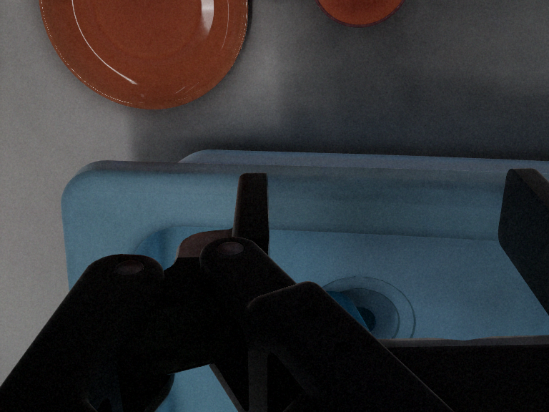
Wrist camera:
[request] What distance is the spot at (201, 123) from the camera at?
a) 56 cm b) 20 cm c) 34 cm
[reply] c) 34 cm
[request] Taking the spot at (85, 331) as the reference, how far behind it is the spot at (225, 172) in depth?
a) 5 cm b) 3 cm c) 9 cm d) 15 cm
[reply] d) 15 cm
[request] Report the depth value at the spot at (289, 25).
a) 31 cm b) 16 cm c) 8 cm d) 4 cm
[reply] a) 31 cm
[request] Am I right that the spot at (520, 345) is closer to the camera than the spot at (507, 244), or not?
a) No b) Yes
[reply] b) Yes
[request] What's the camera depth reading for the spot at (180, 221)?
a) 6 cm b) 10 cm c) 16 cm d) 25 cm
[reply] d) 25 cm
